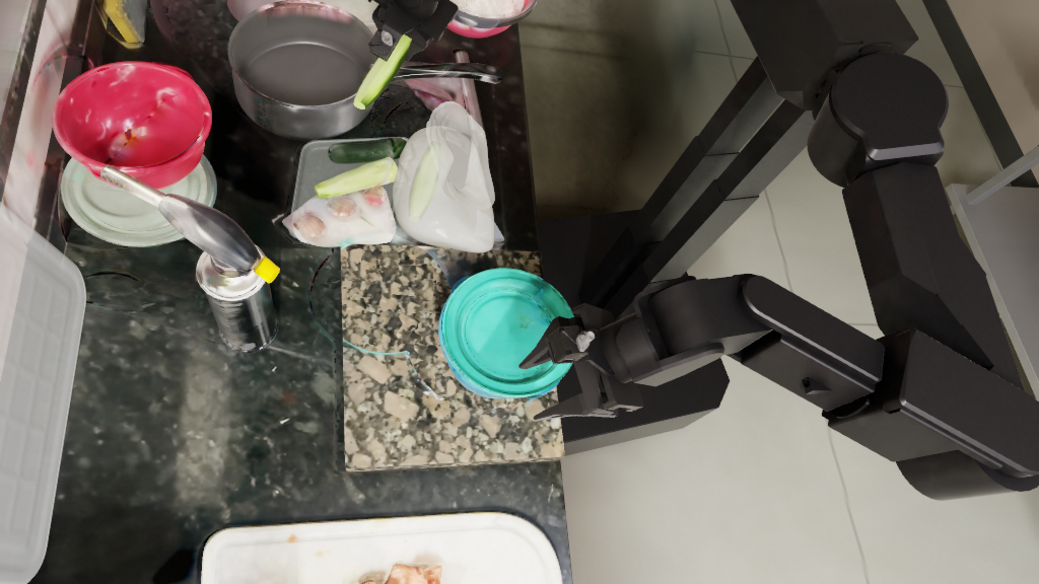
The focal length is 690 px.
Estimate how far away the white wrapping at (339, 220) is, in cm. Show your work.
Actual size ≈ 15.0 cm
Edge pixels: (288, 228), (392, 213)
Size in pixels = √((392 - 288)² + (228 - 213)²) = 105 px
Depth = focal length × actual size / size in pixels = 690 × 15.0 / 105 = 98.6 cm
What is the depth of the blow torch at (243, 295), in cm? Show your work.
Actual size ≈ 7.0 cm
Edge pixels: (212, 309), (269, 285)
Size in pixels = √((269 - 212)² + (309 - 285)²) = 62 px
Depth = focal length × actual size / size in pixels = 690 × 7.0 / 62 = 77.9 cm
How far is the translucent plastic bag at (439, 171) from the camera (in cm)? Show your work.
Actual size ≈ 18.4 cm
Edge pixels: (430, 118), (453, 249)
Size in pixels = √((453 - 430)² + (249 - 118)²) = 133 px
Depth = focal length × actual size / size in pixels = 690 × 18.4 / 133 = 95.5 cm
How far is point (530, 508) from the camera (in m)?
0.911
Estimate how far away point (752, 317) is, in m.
0.617
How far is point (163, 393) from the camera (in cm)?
86.4
